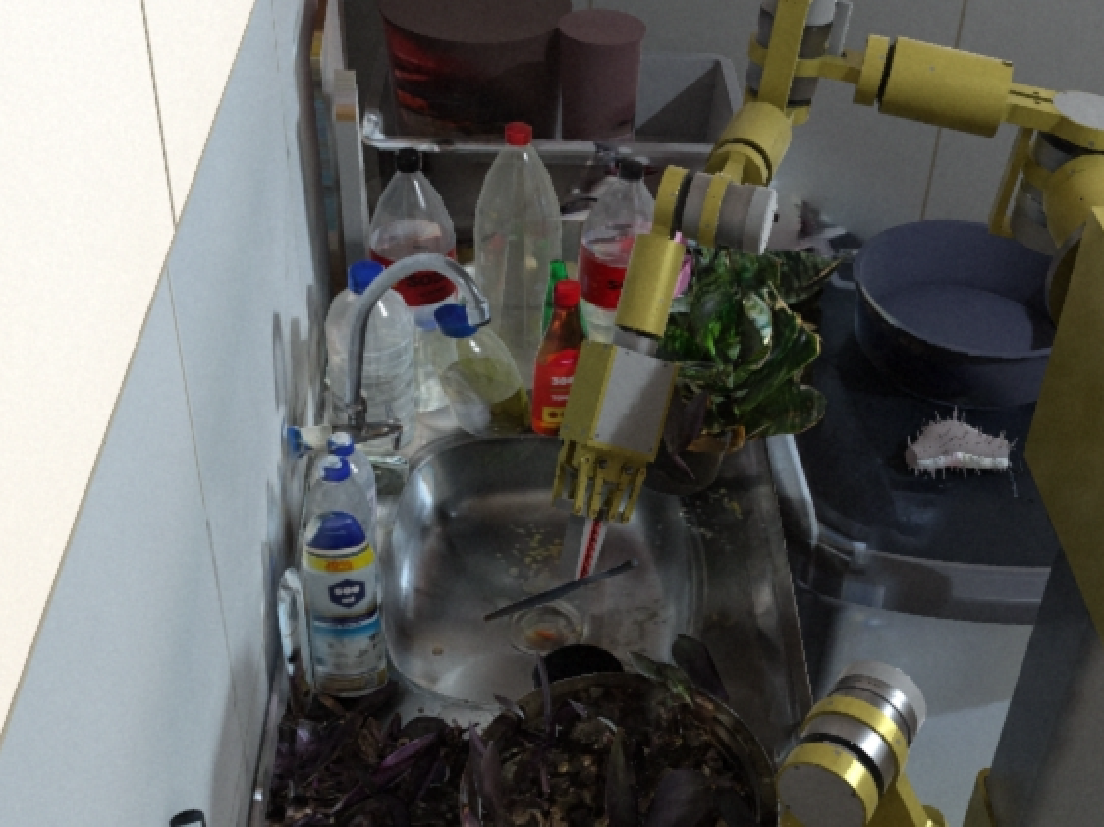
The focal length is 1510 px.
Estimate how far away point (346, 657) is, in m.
1.484
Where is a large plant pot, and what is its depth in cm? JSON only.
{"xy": [731, 735], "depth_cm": 133.3}
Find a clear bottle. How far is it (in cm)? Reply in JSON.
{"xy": [478, 380], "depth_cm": 177.9}
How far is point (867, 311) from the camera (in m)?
2.074
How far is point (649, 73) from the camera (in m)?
2.070
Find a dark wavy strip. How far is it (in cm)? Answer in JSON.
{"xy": [568, 586], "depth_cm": 138.2}
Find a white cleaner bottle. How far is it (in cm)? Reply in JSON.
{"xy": [358, 631], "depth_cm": 146.8}
